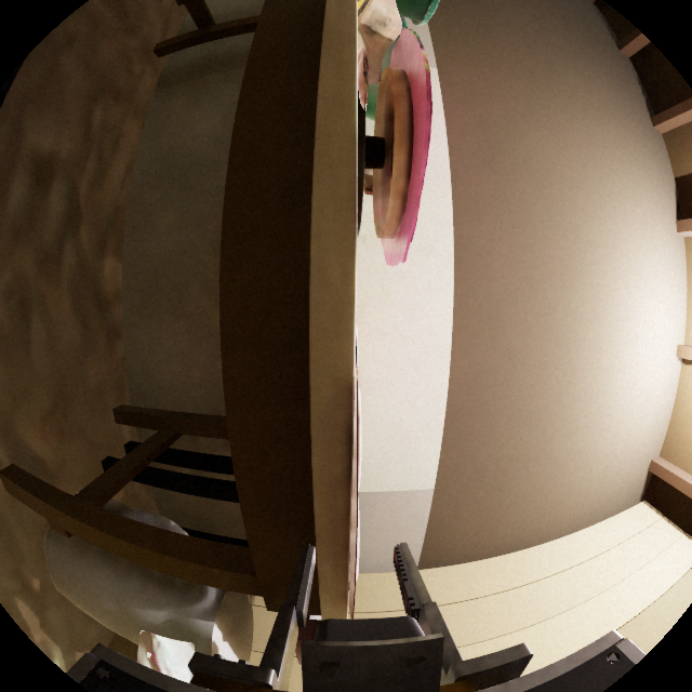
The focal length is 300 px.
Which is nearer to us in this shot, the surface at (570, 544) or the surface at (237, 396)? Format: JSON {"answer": "surface at (237, 396)"}
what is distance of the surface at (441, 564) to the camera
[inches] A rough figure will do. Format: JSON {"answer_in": 41}
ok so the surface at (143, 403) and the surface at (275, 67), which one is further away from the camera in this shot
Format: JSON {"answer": "surface at (143, 403)"}
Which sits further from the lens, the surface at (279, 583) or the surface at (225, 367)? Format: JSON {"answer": "surface at (279, 583)"}
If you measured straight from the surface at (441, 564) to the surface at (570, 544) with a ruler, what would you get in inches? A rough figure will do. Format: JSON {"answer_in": 28}
